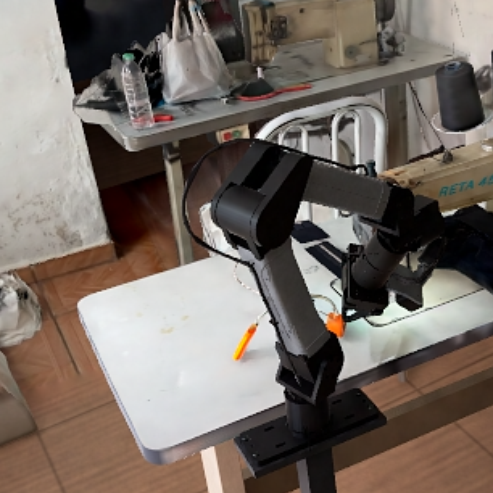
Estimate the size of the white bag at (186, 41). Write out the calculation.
True size ~ 30.8 cm
Endpoints: (177, 0), (201, 101)
Apparent size = sqrt((201 - 177)**2 + (101 - 0)**2) = 104 px
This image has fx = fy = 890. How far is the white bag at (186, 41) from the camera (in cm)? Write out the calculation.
Distance = focal length * true size / apparent size = 890 * 30.8 / 104 = 263.6 cm
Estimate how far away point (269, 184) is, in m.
1.085
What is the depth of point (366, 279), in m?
1.345
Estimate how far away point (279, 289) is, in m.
1.149
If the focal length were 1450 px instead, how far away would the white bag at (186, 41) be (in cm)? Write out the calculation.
Distance = focal length * true size / apparent size = 1450 * 30.8 / 104 = 429.4 cm
